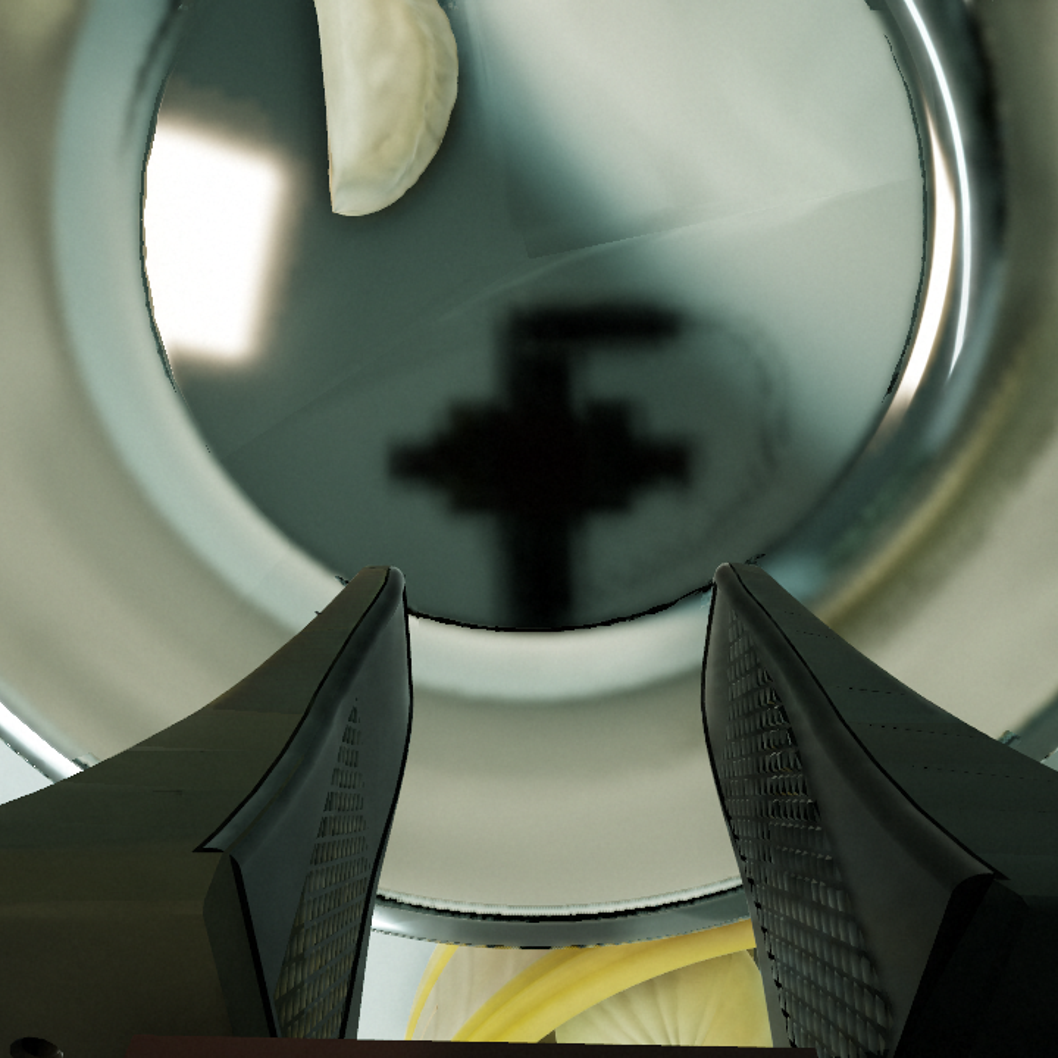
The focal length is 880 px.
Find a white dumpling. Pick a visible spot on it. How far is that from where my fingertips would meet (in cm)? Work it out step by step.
Where the fingertips would meet: pixel (550, 619), depth ≈ 12.3 cm
White dumpling: pixel (369, 132), depth ≈ 19.1 cm
Ahead = object depth - fingertip depth = 19.1 - 12.3 = 6.8 cm
Right of the fingertips ≈ -3.6 cm
Down from the fingertips ≈ -9.8 cm
Distance = √(ahead² + right² + down²) = √(6.8² + (-3.6)² + (-9.8)²) = 12.5 cm
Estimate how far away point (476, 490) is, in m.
0.231
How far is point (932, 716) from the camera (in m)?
0.078
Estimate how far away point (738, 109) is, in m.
0.209
